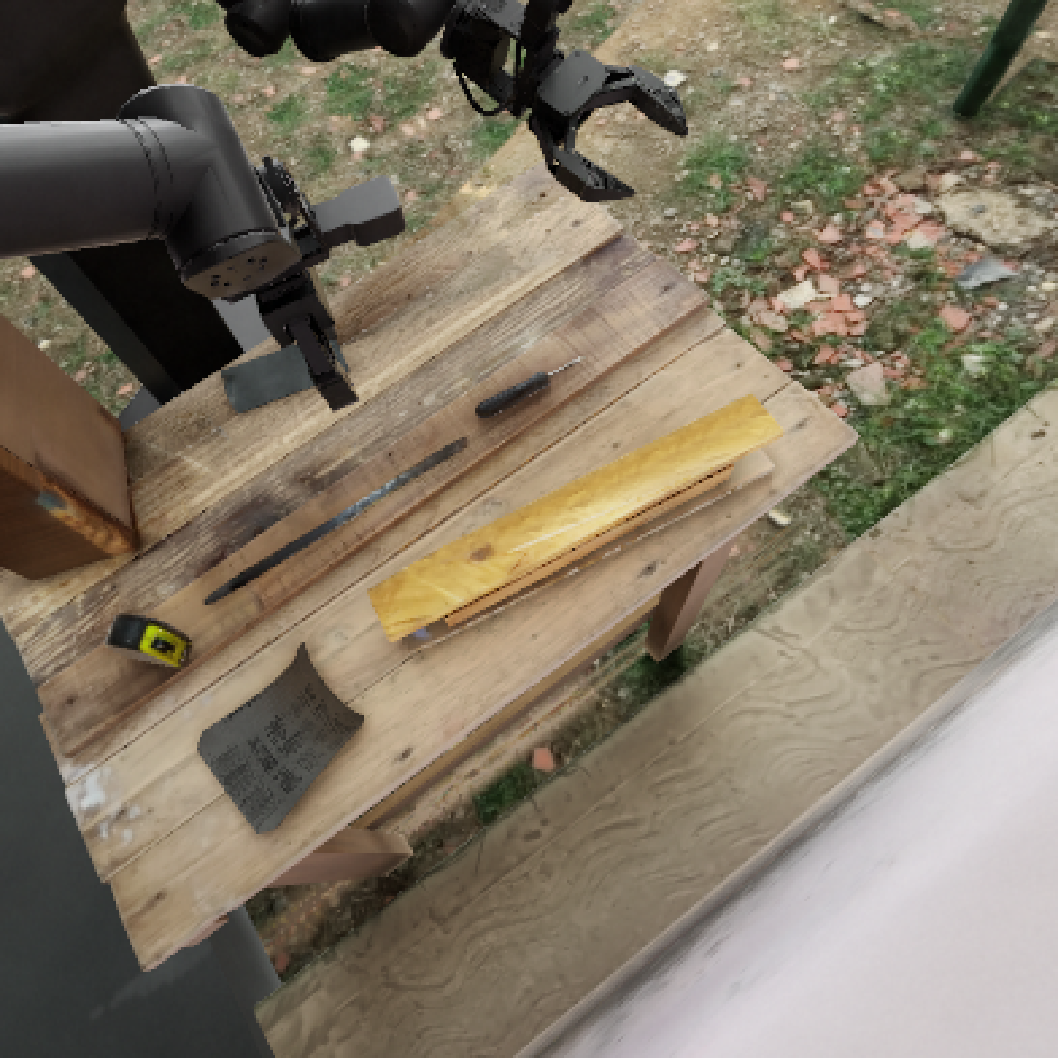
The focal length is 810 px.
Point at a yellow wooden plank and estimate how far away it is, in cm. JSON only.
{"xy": [457, 565], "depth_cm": 79.0}
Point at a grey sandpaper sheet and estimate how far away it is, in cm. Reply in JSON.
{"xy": [268, 738], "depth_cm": 80.0}
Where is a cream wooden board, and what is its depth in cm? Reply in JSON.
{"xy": [438, 632], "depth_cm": 80.9}
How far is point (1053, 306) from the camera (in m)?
1.807
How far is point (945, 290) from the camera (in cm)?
186.7
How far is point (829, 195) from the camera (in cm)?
202.4
